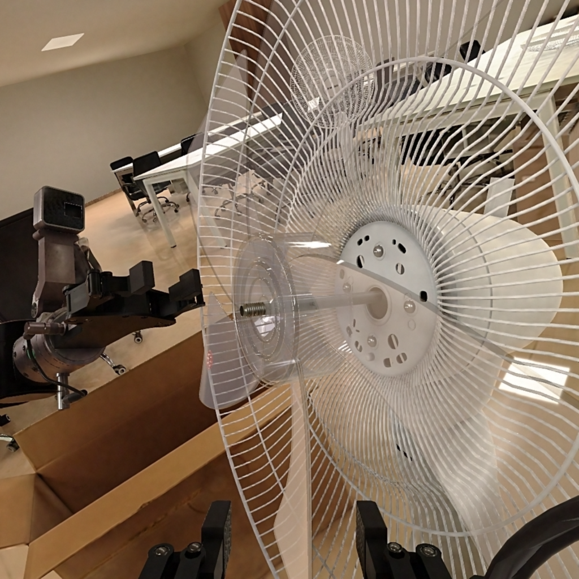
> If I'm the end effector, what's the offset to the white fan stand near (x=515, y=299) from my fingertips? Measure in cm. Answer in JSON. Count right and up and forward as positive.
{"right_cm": 13.6, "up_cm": 8.1, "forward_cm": 9.8}
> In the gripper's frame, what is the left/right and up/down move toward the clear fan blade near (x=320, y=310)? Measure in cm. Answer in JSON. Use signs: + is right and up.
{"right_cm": 1.4, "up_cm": 7.8}
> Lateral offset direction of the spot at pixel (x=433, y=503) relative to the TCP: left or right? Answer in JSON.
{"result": "right"}
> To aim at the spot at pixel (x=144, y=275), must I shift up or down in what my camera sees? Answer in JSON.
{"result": "up"}
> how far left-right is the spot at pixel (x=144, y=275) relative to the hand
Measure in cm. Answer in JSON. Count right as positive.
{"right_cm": -9.7}
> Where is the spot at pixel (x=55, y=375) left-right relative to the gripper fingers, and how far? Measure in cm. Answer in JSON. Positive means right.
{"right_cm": -22.0}
